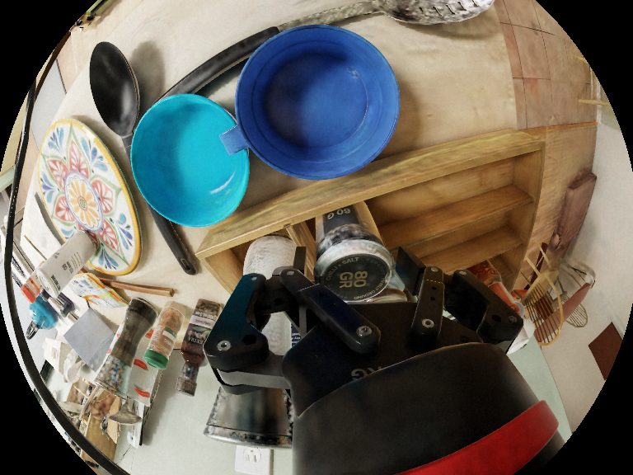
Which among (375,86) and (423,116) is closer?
(375,86)

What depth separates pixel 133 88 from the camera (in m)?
0.129

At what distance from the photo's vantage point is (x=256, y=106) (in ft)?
0.493

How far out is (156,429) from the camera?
270mm

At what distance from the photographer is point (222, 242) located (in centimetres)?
18.1

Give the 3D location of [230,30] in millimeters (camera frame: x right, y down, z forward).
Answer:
(-71, -171, 118)

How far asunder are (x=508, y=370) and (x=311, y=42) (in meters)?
0.197

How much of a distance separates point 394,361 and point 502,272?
30.0cm

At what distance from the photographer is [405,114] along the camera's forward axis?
166 millimetres

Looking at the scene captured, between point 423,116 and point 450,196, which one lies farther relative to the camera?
point 450,196

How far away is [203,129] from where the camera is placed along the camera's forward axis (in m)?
0.166

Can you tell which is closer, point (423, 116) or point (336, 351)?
point (336, 351)

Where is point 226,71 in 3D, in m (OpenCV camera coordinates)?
(-0.076, -0.140, 0.140)

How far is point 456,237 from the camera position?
0.236 meters

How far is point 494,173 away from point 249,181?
0.263 metres

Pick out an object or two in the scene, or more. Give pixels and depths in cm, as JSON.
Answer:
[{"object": "patterned round plate", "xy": [102, 204], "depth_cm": 19.9}, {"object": "light blue bowl", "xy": [186, 161], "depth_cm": 18.2}, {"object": "black spoon", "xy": [122, 95], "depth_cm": 13.0}, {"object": "blue grey tissue box", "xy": [95, 340], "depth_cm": 33.0}, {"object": "dark blue bowl", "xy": [344, 93], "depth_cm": 15.6}]

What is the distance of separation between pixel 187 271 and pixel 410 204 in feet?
0.946

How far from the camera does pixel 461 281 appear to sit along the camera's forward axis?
109mm
